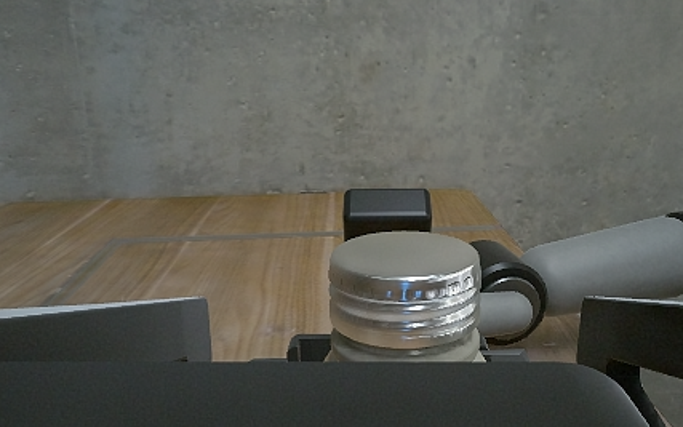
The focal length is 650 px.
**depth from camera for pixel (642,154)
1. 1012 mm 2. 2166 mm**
1

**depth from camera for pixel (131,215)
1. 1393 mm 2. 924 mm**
2

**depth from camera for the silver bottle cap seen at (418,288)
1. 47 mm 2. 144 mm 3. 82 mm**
2

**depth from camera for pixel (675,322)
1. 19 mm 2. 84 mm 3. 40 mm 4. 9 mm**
2

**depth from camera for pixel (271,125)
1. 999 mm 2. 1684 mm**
1

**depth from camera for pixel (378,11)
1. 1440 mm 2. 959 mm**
2

